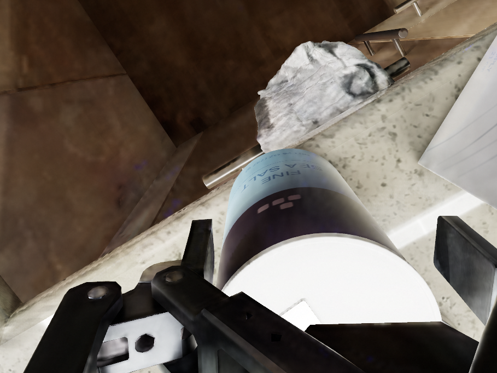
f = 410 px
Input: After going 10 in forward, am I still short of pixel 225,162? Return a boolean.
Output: True
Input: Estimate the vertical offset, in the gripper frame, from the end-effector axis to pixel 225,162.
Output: Move 3.2 in down.
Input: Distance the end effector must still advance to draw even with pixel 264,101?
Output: Estimated 8.8 in.
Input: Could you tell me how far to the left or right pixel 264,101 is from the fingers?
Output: It's 0.5 in to the left.
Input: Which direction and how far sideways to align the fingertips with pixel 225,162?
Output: Close to 2.2 in to the left.
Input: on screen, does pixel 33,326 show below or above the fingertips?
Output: In the picture, pixel 33,326 is below the fingertips.
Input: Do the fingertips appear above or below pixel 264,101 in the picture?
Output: The fingertips appear below pixel 264,101 in the picture.
